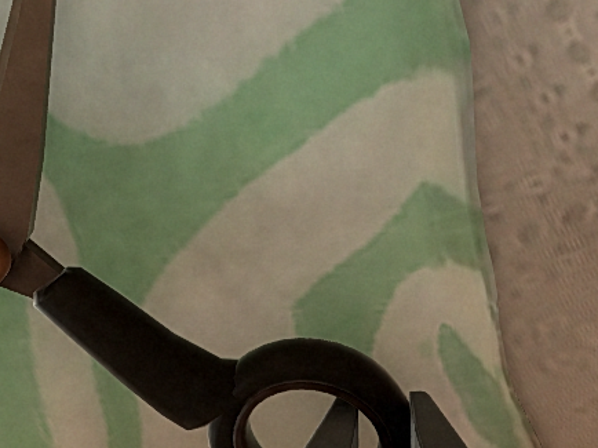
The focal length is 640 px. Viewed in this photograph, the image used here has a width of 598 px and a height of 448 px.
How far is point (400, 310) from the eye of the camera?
0.145 metres

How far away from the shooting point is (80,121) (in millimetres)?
132

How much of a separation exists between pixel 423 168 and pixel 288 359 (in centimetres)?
5.1

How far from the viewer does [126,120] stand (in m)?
0.132

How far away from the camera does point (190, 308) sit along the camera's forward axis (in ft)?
0.492

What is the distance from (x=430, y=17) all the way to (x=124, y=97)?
61 mm

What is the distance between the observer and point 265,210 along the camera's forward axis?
0.451 feet

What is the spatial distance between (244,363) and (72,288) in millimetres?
27

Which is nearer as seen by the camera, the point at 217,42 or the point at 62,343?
the point at 217,42

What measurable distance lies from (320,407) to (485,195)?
6.6 cm

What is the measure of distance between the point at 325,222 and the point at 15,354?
3.16 inches

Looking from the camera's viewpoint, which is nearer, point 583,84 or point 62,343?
point 583,84

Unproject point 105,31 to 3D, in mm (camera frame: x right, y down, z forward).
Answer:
(-36, -36, 123)

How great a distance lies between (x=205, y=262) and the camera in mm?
145

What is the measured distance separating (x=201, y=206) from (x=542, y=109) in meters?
0.073

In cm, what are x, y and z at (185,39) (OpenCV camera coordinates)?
(-2.1, -3.5, 12.3)

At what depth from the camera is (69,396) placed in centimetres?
16.4

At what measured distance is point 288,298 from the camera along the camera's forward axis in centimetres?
14.6

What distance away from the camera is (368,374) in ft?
0.332

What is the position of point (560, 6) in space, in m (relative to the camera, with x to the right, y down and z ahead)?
(0.049, -0.041, 0.114)
